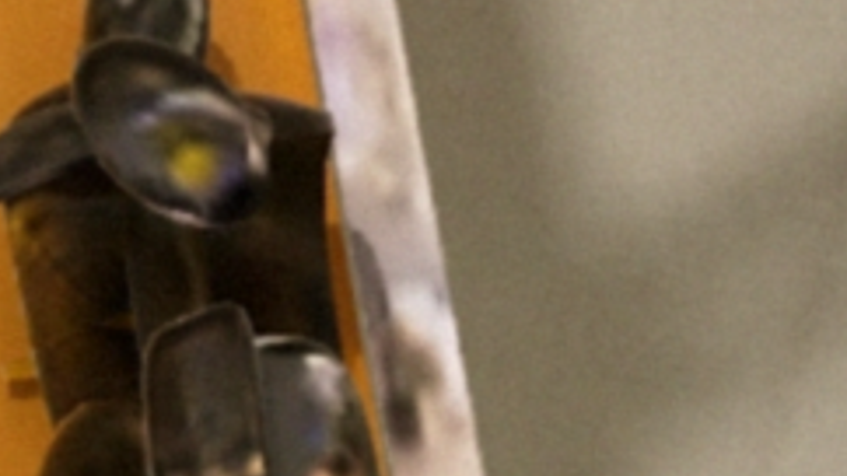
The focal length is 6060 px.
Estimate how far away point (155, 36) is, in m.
0.757
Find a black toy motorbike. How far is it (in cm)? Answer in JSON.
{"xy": [162, 362], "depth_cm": 73.0}
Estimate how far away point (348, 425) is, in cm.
73.7
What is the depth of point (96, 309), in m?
0.770
